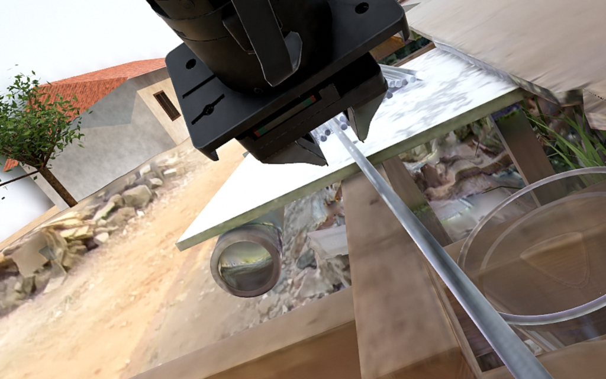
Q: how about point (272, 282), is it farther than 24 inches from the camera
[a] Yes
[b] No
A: [b]
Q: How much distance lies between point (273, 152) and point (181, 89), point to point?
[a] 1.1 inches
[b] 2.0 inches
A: [b]
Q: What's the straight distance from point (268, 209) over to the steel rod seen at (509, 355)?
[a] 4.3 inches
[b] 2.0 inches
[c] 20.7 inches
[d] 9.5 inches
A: [d]
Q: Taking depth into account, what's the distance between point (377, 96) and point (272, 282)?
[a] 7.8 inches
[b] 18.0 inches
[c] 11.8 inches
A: [a]
